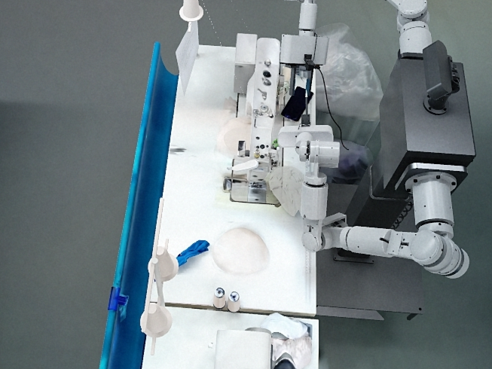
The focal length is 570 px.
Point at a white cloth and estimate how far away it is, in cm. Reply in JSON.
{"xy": [273, 324], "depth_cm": 180.9}
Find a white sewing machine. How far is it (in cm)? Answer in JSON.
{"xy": [255, 78], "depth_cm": 201.6}
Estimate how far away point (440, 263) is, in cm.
139.6
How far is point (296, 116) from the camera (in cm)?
218.2
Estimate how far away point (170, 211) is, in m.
2.009
